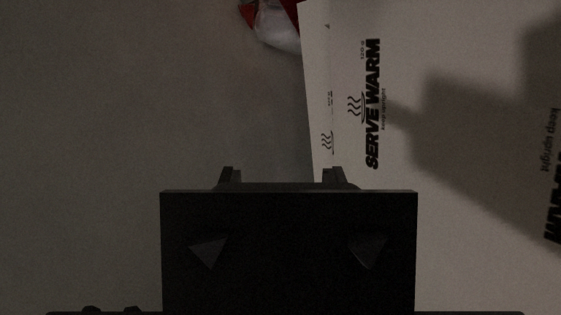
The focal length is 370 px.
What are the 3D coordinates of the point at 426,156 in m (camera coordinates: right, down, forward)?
(0.072, -0.001, 0.180)

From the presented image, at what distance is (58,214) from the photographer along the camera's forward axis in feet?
1.49

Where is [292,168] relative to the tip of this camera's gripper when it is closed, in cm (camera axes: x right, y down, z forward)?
(1.8, 0.9, 44.5)

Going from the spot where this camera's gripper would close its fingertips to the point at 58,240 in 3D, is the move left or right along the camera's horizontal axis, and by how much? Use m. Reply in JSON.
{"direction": "left", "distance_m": 0.274}

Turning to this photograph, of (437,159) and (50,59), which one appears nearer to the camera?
(437,159)

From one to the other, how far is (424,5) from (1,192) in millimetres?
493

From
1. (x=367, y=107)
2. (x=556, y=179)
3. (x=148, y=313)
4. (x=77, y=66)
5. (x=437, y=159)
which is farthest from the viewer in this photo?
(x=77, y=66)

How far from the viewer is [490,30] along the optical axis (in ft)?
0.46

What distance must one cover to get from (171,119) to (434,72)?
42.5 centimetres

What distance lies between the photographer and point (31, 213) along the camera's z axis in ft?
1.46

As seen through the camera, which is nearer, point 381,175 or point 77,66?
point 381,175

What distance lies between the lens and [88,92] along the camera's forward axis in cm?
48.7

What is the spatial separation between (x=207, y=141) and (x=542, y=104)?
458mm

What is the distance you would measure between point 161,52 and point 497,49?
0.48 metres

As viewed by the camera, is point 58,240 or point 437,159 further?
point 58,240

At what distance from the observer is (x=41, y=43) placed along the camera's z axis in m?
0.47

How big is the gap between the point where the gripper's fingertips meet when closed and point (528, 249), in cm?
10.0

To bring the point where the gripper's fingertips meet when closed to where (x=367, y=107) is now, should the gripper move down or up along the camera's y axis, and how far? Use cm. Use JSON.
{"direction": "up", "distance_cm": 3.8}

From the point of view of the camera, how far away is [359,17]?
20.0 centimetres

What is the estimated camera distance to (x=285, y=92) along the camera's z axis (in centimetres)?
60.2

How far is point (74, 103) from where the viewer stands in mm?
479

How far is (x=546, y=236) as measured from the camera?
13.6 centimetres

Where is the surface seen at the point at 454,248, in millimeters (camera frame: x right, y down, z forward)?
(84, 44, 176)

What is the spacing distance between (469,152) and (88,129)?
466 mm

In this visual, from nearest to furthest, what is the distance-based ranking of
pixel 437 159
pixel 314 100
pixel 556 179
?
pixel 556 179 → pixel 437 159 → pixel 314 100

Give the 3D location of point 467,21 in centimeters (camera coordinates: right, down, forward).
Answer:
(7.5, -5.5, 14.7)

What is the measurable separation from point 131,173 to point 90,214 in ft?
0.23
